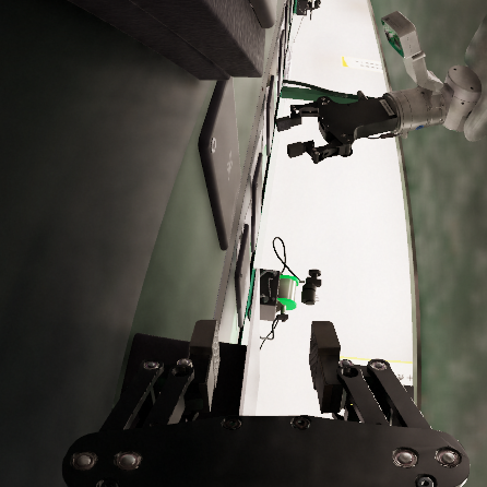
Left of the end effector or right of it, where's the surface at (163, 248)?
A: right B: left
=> B
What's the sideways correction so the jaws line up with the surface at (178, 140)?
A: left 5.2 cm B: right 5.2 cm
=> A
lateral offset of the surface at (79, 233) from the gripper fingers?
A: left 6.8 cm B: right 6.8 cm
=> A
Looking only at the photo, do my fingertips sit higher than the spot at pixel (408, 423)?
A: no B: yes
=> B
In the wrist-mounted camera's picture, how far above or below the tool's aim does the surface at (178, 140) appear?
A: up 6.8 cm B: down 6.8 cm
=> A
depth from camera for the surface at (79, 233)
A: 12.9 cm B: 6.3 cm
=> A
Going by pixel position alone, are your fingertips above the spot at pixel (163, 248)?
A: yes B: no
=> B
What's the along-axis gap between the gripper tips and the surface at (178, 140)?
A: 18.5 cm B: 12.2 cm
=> B
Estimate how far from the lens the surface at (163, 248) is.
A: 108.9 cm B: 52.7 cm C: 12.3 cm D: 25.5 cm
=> D
